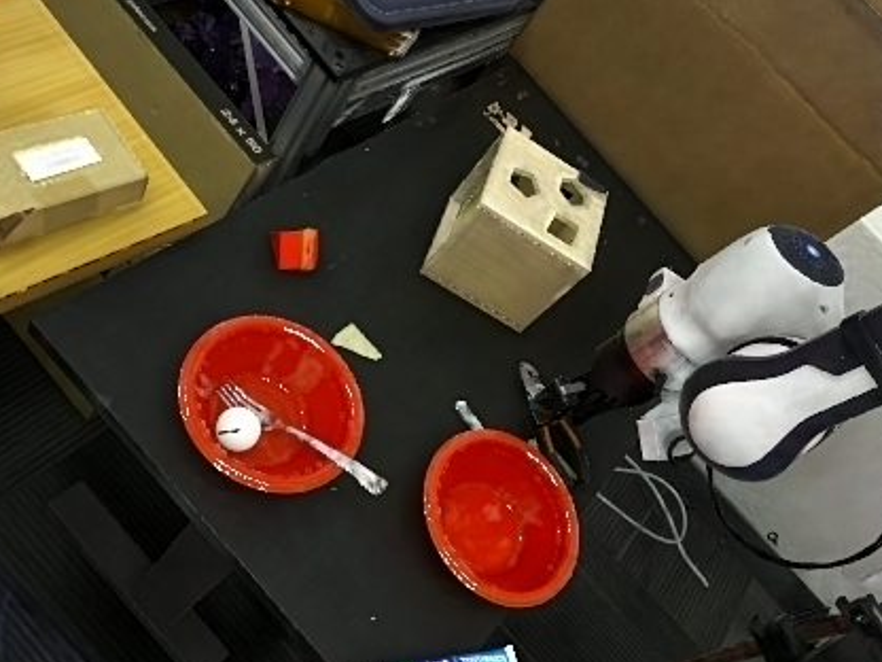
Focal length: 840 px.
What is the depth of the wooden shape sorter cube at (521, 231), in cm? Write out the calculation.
True size ≈ 19.0 cm
Edges: (476, 305), (564, 163)
Apparent size = √((564 - 476)² + (305 - 163)²) = 167 px
Distance from the camera = focal length · true size / apparent size = 840 · 19.0 / 167 = 95.6 cm
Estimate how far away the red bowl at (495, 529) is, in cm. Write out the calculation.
True size ≈ 17.5 cm
Edges: (459, 435), (543, 602)
Apparent size = √((543 - 459)² + (602 - 435)²) = 187 px
Distance from the camera = focal length · true size / apparent size = 840 · 17.5 / 187 = 78.6 cm
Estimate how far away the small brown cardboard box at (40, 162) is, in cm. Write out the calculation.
True size ≈ 9.5 cm
Edges: (28, 125), (62, 228)
Apparent size = √((62 - 28)² + (228 - 125)²) = 108 px
Distance from the camera = focal length · true size / apparent size = 840 · 9.5 / 108 = 73.9 cm
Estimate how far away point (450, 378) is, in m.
0.934
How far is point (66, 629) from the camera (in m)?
1.321
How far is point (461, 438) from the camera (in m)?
0.836
